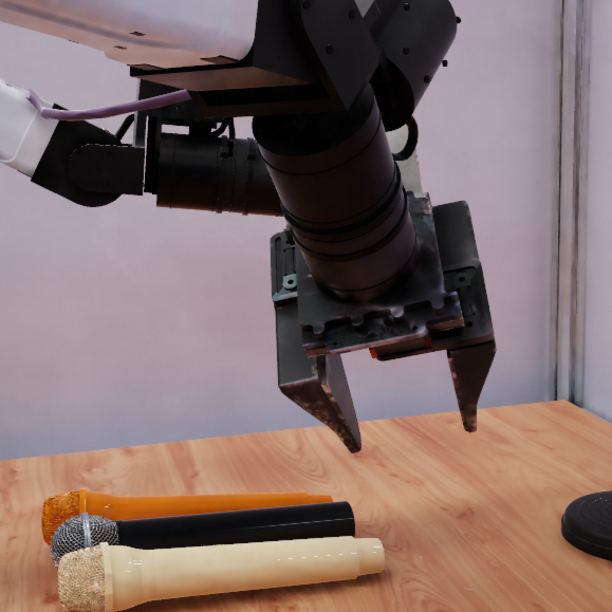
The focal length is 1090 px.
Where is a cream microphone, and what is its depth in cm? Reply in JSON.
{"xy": [201, 571], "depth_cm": 76.5}
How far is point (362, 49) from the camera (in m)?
0.454
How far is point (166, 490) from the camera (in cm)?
101.1
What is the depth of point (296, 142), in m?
0.478
